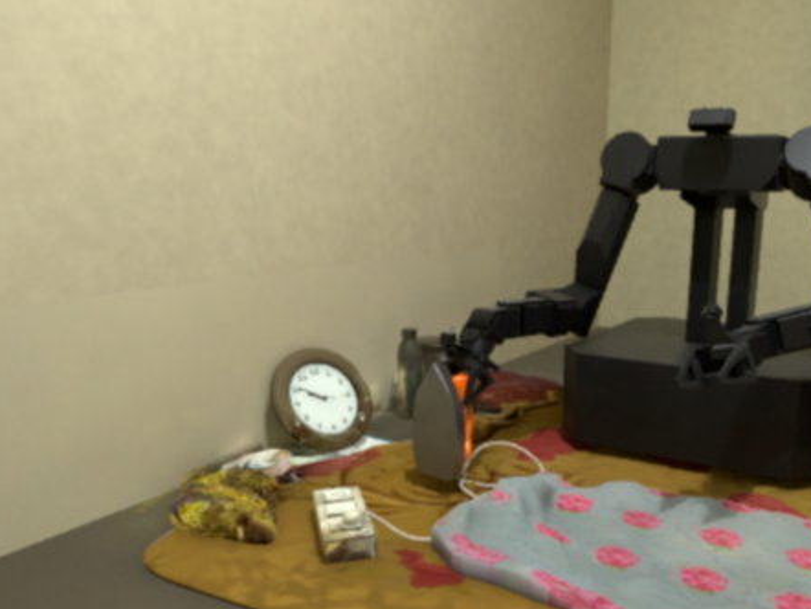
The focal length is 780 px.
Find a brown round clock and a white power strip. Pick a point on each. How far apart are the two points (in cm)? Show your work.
Brown round clock: pixel (323, 389), depth ≈ 181.4 cm
White power strip: pixel (334, 536), depth ≈ 126.1 cm
Offset in the image plane ≈ 27.4 cm
Depth offset = 181.4 - 126.1 = 55.3 cm
Total distance = √(offset in the image plane² + depth offset²) = √(27.4² + 55.3²) = 61.7 cm
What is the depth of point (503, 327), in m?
1.59
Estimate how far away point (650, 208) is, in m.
3.23
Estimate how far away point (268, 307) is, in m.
1.73
